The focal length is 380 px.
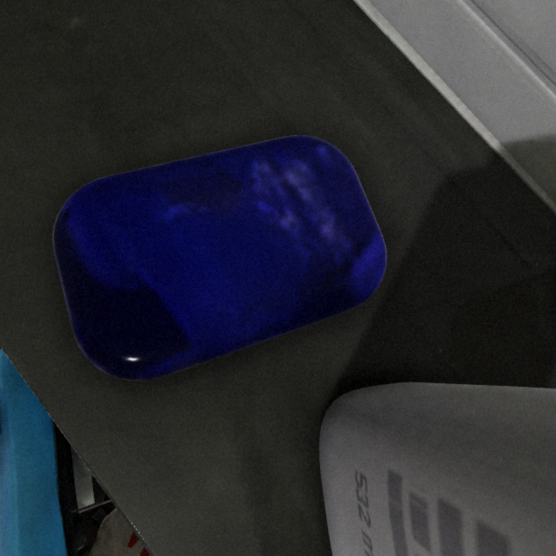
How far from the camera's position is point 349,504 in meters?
0.099

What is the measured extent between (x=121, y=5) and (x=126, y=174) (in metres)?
0.093

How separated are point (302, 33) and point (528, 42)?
0.305 ft

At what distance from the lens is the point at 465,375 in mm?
146

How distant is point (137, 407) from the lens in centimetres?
12.5

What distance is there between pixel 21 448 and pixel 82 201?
0.153 m

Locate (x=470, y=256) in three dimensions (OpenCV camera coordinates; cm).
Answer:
(8.2, -0.9, 15.9)

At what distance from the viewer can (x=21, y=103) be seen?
14.3cm

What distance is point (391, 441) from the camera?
0.266 feet

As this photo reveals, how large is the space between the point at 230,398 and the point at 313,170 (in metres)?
0.086

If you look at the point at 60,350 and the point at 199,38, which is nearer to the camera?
the point at 60,350

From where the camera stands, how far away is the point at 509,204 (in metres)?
0.168

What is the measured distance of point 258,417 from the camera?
131mm

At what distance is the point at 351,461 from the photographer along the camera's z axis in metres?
0.098

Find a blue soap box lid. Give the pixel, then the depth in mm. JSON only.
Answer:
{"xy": [192, 240], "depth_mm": 123}

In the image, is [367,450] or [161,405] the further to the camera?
[161,405]

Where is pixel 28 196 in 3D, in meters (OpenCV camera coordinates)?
(-0.090, -0.030, 0.135)

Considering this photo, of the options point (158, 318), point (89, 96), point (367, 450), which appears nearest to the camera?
point (367, 450)
